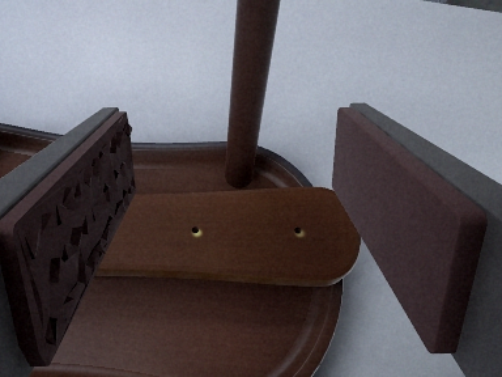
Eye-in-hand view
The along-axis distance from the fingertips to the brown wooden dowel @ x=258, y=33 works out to 6.4 cm.
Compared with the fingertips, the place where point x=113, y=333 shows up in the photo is lower.
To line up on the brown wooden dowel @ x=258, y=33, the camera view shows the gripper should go up.
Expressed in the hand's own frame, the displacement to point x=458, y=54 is 15.4 cm to the right, 0.1 cm up and 20.3 cm forward.
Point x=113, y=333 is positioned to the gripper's left.
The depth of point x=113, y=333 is 19.2 cm.
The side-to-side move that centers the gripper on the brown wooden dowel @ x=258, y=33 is 0.9 cm to the right.
